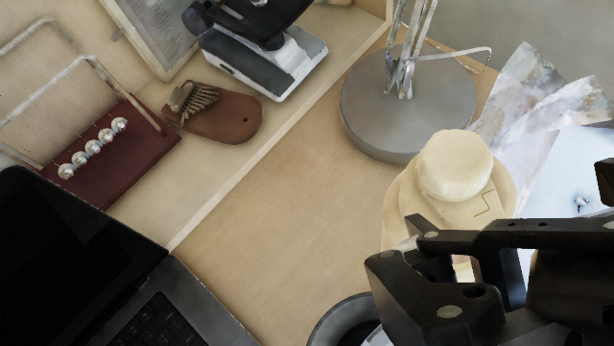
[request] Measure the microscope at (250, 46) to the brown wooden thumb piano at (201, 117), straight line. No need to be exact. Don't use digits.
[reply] Twelve centimetres
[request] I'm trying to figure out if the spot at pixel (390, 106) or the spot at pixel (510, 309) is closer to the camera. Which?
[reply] The spot at pixel (510, 309)
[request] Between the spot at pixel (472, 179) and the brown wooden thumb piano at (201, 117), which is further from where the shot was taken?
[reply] The brown wooden thumb piano at (201, 117)
